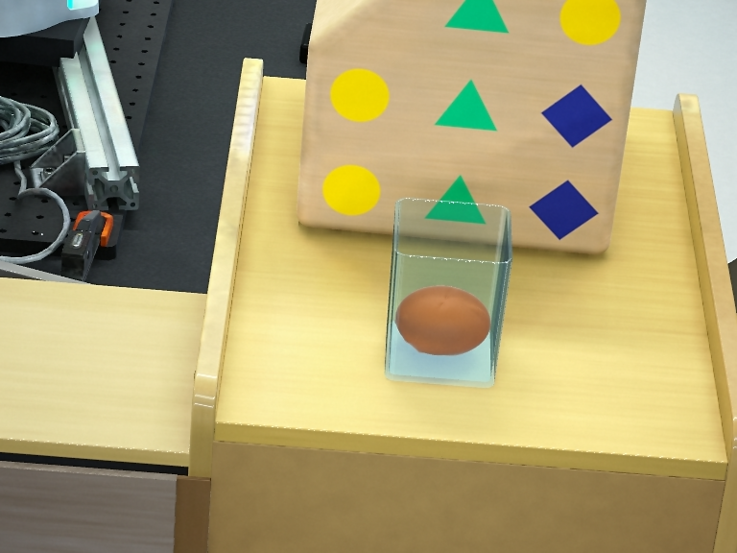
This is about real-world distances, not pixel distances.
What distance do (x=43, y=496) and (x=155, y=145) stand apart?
2.880 ft

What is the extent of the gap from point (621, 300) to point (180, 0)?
1.064 metres

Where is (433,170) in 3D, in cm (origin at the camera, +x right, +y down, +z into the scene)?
(3.6, -5.9, 141.7)

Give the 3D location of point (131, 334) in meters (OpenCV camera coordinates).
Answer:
(-0.127, 0.031, 1.378)

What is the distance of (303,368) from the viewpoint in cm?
132.4

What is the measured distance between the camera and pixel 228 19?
2359 mm

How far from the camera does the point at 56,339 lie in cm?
136.8

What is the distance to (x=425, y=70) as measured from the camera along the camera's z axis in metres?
1.386

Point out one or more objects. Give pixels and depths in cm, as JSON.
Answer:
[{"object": "grey cable", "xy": [20, 120], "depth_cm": 209.4}, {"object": "glass", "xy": [460, 337], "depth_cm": 130.5}]

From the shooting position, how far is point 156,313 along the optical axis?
1398mm

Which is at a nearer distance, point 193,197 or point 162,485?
point 162,485

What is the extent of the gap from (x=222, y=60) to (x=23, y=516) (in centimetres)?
103.7

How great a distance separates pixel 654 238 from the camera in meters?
1.468

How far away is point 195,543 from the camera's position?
1310 millimetres

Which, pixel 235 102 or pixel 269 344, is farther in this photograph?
pixel 235 102

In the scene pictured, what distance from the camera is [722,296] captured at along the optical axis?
1.382 m

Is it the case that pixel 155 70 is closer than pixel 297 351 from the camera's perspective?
No

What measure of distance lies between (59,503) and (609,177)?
0.356 meters
